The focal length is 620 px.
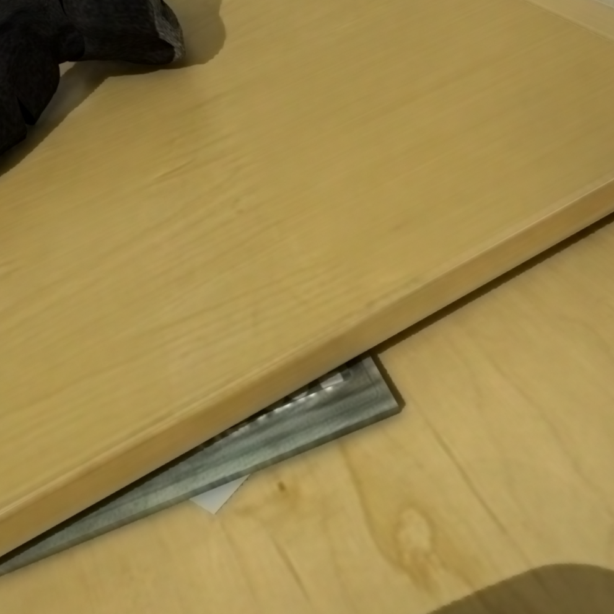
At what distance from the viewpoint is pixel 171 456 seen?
211 mm

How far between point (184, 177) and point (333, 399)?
124mm

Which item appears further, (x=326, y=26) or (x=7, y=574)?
(x=326, y=26)

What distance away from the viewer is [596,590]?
0.18 meters

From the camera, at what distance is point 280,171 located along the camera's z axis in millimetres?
269

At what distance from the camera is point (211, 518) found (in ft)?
0.71

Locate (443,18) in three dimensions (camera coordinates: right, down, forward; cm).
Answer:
(7.2, -15.3, 32.7)

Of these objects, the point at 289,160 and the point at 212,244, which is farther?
the point at 289,160

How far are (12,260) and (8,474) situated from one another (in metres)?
0.10

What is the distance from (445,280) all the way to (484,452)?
61mm

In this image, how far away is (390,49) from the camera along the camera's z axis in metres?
0.32

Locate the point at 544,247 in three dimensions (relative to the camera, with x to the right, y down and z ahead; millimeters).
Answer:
(92, -23, 240)

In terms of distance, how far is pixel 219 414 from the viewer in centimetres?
20.8

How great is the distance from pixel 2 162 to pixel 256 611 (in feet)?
0.82

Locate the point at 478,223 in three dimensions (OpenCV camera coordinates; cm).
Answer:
(6.4, -3.1, 22.8)

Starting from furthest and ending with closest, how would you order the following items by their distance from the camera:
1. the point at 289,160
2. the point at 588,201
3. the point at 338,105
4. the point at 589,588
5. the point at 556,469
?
the point at 338,105
the point at 289,160
the point at 588,201
the point at 556,469
the point at 589,588

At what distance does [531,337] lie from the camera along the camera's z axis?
0.781 ft

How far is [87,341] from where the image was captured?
22.6 centimetres

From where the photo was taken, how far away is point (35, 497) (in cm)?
19.1

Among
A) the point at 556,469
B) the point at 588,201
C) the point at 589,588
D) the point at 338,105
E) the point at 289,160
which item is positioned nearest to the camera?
the point at 589,588

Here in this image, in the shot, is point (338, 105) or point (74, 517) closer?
point (74, 517)

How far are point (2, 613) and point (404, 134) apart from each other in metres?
0.24
